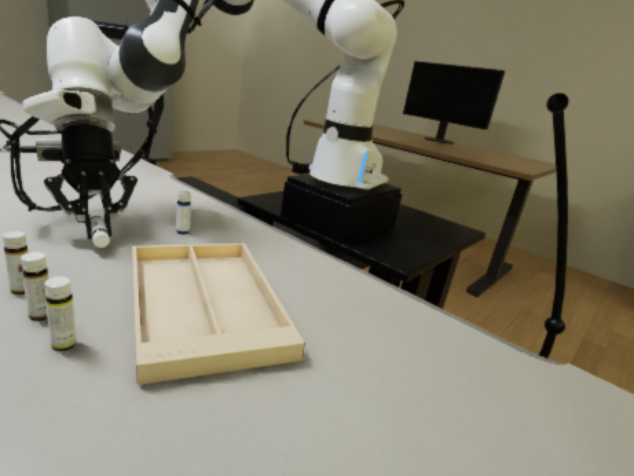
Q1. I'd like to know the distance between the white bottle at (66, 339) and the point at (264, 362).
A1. 20.9 centimeters.

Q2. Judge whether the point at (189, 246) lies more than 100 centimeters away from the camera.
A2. No.

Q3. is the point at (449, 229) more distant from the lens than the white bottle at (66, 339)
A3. Yes.

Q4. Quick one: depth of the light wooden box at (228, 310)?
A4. 53.5 centimeters.

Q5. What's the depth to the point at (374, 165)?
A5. 103.2 centimeters.

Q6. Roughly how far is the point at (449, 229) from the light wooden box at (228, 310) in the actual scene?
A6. 83.8 centimeters.

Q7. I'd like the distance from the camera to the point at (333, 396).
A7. 42.4 centimeters.

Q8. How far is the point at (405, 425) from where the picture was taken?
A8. 40.4 centimeters.

